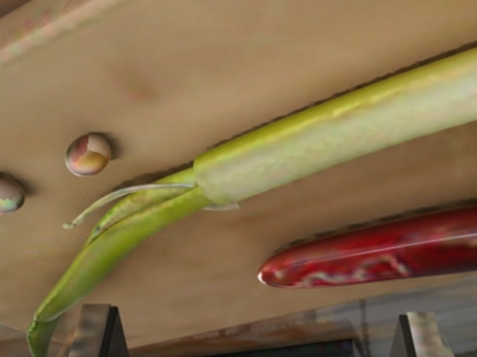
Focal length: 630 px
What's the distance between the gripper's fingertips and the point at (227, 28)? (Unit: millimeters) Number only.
74
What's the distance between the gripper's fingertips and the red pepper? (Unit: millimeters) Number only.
124
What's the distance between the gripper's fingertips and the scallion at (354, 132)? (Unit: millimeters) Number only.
66
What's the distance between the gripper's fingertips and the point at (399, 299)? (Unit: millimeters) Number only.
279
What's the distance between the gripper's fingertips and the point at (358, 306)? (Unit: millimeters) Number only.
283
